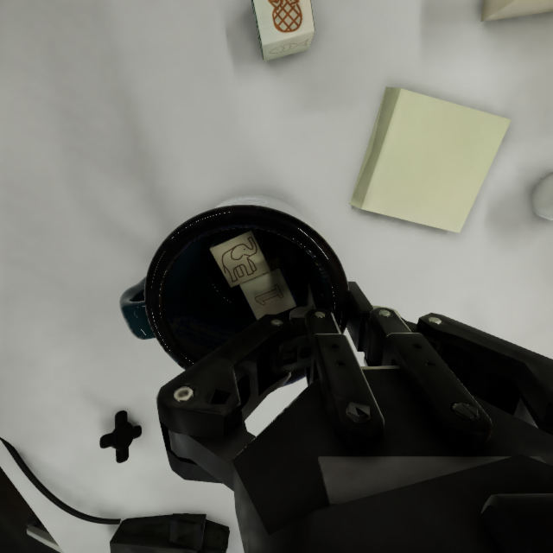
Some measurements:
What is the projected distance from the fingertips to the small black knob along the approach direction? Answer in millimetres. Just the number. 53
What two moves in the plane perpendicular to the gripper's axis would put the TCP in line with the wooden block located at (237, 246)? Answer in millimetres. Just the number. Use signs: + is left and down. (+55, -23)
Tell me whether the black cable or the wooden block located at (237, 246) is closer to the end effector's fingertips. wooden block
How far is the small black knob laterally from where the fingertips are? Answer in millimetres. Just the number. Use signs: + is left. +176
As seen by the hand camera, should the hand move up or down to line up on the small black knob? down
